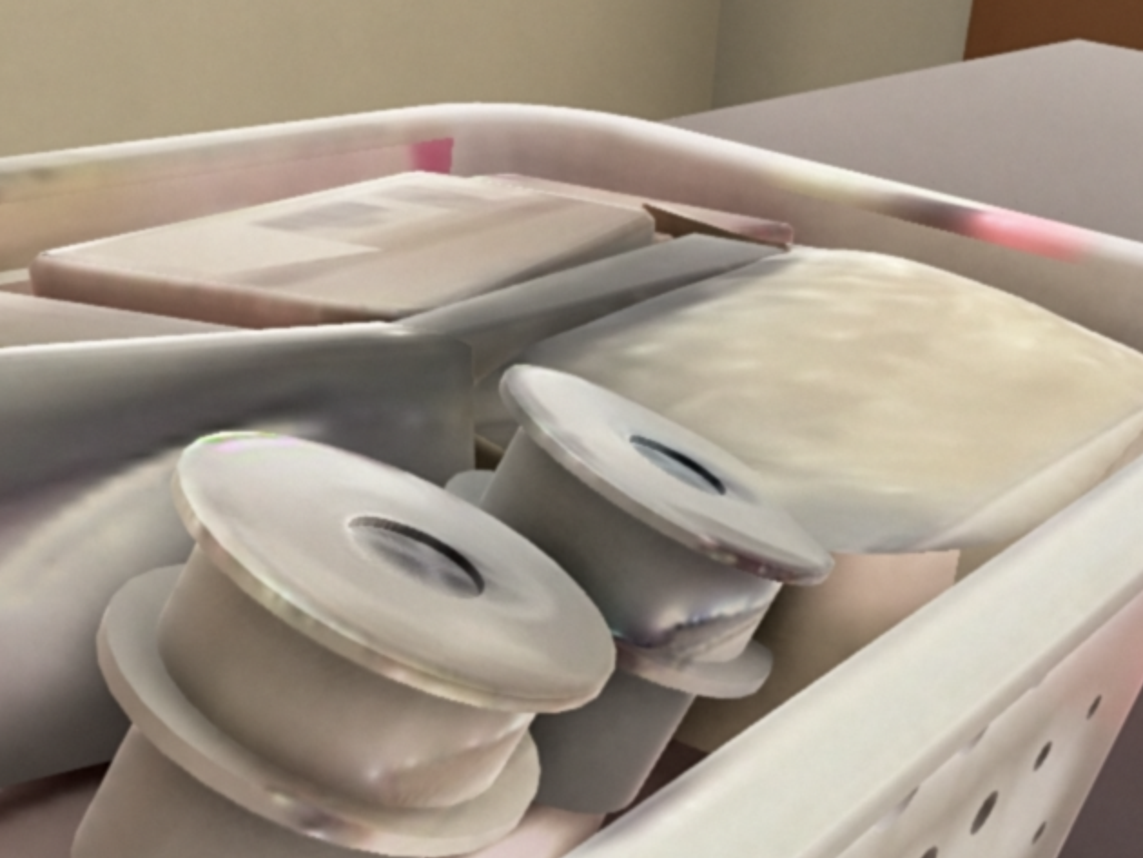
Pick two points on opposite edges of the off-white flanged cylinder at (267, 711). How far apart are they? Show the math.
True size ≈ 3.8 cm
Endpoints: (99, 627), (509, 832)
Size in the image = √((509 − 99)² + (832 − 627)²) = 458 px
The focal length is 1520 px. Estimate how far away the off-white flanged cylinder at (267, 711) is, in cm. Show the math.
Distance from the camera = focal length × true size ÷ size in the image = 1520 × 3.8 ÷ 458 = 12.6 cm
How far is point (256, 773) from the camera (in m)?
0.121
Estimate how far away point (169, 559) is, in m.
0.167
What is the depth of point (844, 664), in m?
0.127
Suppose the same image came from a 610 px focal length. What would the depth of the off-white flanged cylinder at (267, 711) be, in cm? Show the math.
Distance from the camera = focal length × true size ÷ size in the image = 610 × 3.8 ÷ 458 = 5.1 cm
